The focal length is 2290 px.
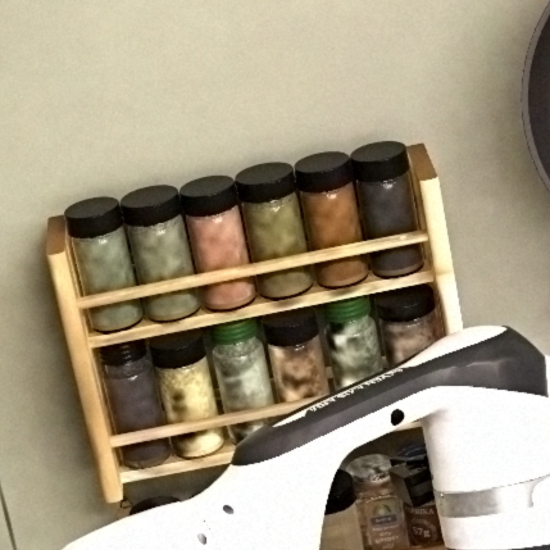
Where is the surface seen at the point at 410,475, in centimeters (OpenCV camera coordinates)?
(11.3, 16.6, 190.3)

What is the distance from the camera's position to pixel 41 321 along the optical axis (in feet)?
6.541

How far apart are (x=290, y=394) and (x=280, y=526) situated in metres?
0.381

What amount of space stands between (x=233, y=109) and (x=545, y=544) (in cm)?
47.5

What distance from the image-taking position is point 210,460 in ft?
6.508

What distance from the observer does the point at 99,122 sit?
192.9 cm

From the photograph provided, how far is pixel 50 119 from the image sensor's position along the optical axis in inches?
75.77

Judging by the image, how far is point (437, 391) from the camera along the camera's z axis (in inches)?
65.84

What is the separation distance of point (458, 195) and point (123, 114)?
29.7 centimetres

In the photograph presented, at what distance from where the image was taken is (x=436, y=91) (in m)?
1.939

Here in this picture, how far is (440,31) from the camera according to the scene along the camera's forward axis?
192.0cm

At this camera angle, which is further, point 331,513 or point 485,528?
point 331,513

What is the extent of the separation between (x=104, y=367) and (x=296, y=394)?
7.04 inches

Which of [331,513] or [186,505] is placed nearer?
[186,505]

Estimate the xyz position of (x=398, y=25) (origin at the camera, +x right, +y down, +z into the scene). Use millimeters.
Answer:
(102, -208, 1915)

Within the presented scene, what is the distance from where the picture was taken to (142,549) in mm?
1549
